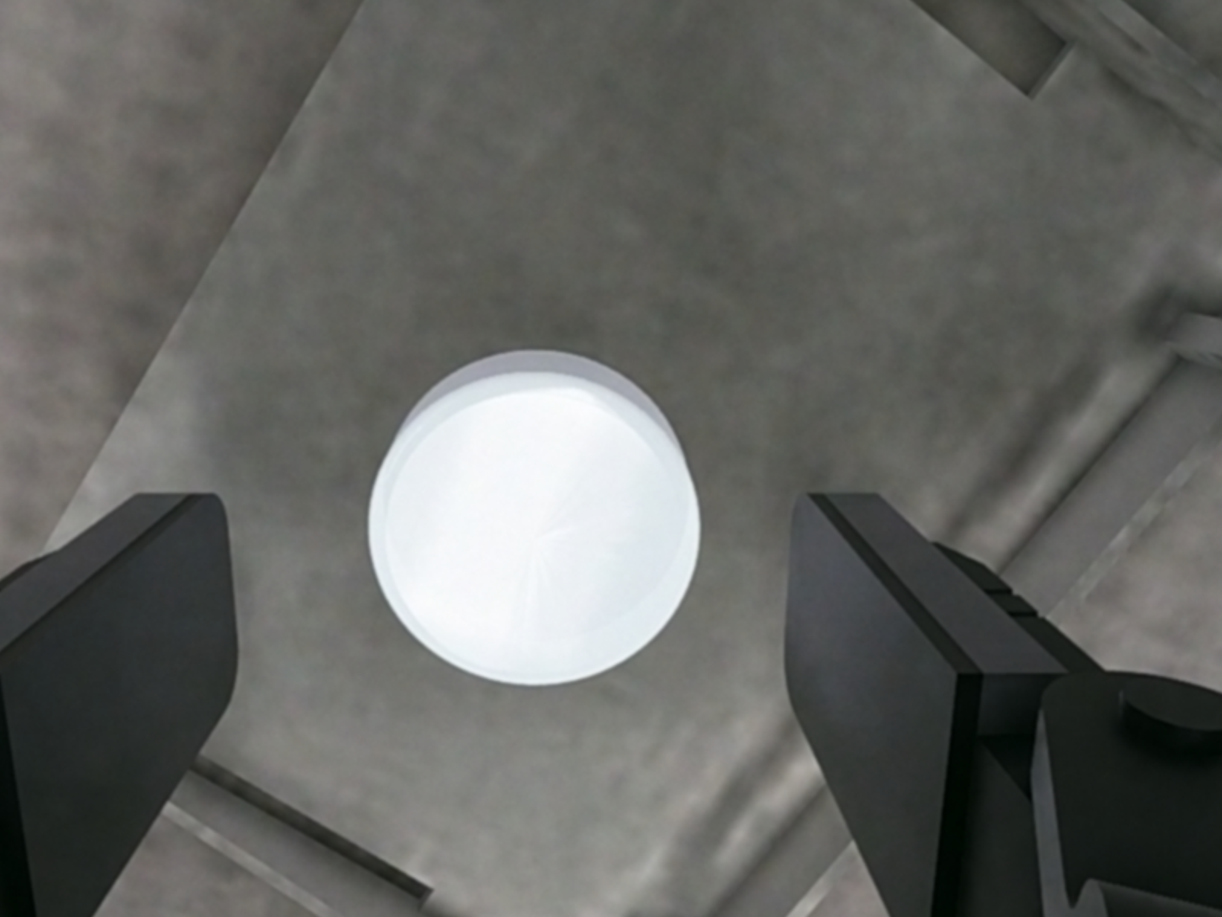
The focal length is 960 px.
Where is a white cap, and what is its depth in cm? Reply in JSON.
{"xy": [513, 534], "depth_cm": 10.5}
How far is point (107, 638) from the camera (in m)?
0.069
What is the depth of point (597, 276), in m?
0.111
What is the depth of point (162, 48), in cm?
10.7
